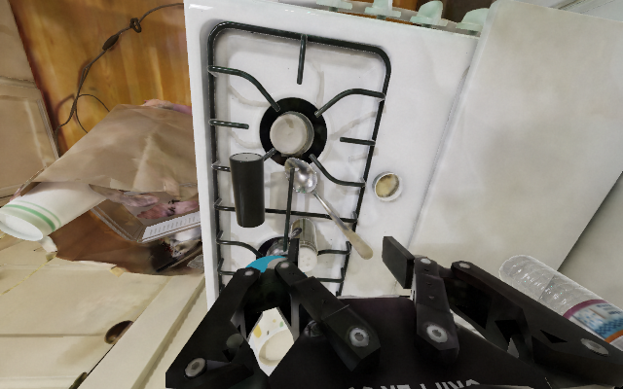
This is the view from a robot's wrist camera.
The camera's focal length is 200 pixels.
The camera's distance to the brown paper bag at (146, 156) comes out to 39.6 cm.
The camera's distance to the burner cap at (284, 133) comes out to 28.8 cm.
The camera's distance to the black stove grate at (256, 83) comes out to 23.1 cm.
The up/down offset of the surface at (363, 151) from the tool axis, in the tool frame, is 7.9 cm up.
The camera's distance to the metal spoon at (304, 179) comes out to 31.8 cm.
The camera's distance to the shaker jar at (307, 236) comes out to 29.3 cm.
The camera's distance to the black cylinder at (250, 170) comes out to 22.7 cm.
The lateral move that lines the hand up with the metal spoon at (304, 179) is 2.8 cm left.
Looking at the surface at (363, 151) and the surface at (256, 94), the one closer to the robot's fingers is the surface at (363, 151).
